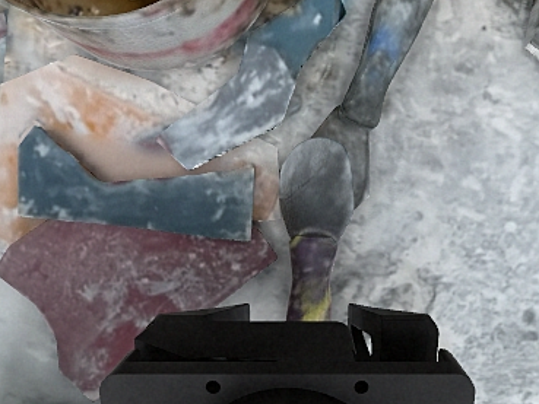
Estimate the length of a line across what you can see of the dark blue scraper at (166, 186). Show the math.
Actual size ≈ 16.0 cm
Opposite edges: (17, 170), (252, 196)
Size in the image = √((252 - 17)² + (196 - 170)²) = 236 px
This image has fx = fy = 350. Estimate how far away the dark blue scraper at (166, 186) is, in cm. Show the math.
Depth = focal length · actual size / size in the image = 350 · 16.0 / 236 = 23.7 cm
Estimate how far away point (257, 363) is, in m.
0.099
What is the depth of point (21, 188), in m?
0.243
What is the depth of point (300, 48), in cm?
24.3
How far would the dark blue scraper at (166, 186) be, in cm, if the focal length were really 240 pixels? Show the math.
Depth = focal length · actual size / size in the image = 240 · 16.0 / 236 = 16.3 cm
